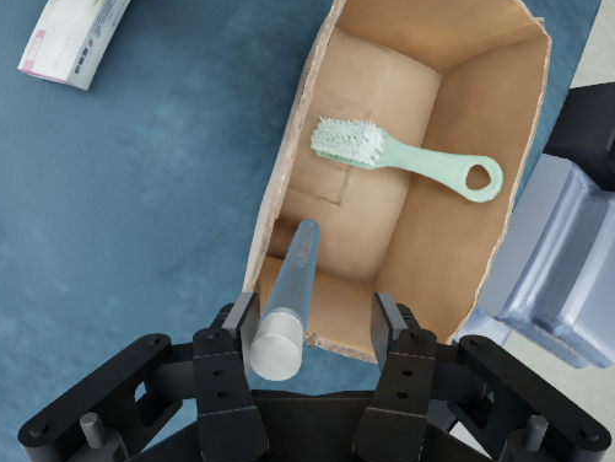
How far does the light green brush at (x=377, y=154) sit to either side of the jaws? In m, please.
Right: 0.044 m.
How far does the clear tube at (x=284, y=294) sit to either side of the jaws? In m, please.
Left: 0.014 m.
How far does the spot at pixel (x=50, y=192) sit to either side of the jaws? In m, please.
Left: 0.253 m.
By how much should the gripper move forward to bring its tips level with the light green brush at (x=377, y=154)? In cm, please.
About 13.9 cm.
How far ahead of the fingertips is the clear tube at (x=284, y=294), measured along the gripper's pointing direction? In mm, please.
About 13 mm.
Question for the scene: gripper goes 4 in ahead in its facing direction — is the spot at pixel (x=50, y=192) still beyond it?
Yes.
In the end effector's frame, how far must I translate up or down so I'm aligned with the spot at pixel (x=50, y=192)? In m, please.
Up: 0.049 m.
